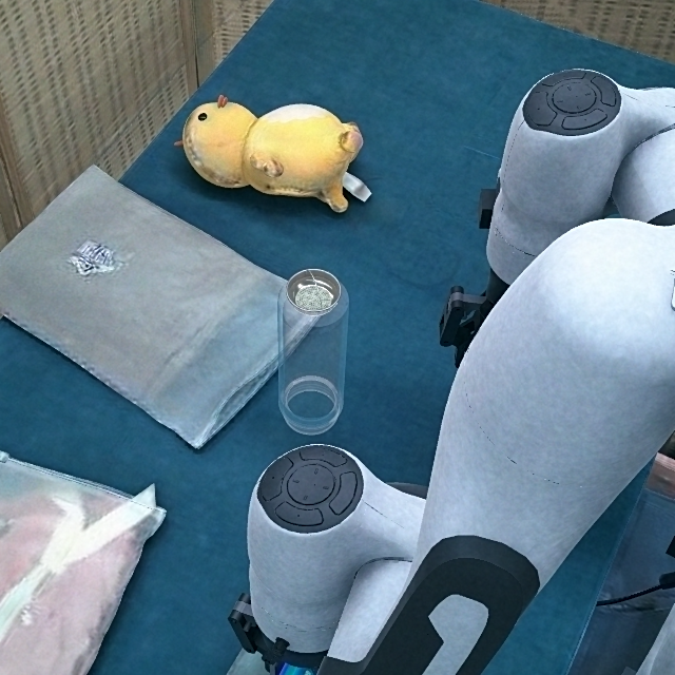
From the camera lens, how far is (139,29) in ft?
6.508

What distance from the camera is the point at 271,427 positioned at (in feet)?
4.173

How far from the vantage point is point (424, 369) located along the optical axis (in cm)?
132.3

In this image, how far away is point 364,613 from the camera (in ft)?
2.591

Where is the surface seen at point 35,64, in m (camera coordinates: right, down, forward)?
(-0.441, -0.398, 1.777)

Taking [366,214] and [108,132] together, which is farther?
[108,132]

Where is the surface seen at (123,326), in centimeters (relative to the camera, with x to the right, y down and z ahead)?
(-23.2, -1.2, 131.9)

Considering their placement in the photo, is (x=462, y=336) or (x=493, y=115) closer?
(x=462, y=336)

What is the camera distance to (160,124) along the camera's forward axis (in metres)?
2.177

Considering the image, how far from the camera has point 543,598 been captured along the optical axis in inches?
45.88

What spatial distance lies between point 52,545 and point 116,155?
3.494 feet

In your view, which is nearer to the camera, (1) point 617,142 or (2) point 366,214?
(1) point 617,142

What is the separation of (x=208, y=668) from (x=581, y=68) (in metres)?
0.951

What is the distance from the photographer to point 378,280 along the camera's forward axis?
1.397 m

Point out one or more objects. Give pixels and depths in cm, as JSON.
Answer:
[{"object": "clear bottle", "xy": [302, 335], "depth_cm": 112.4}, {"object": "yellow plush toy", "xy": [281, 138], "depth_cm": 139.2}, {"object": "grey frosted zip bag", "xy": [179, 316], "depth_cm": 133.0}, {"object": "small silver tea strainer", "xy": [315, 294], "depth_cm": 113.5}]

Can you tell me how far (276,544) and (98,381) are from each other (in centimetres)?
55.5

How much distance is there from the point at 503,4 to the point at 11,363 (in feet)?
3.566

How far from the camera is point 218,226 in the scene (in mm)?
1439
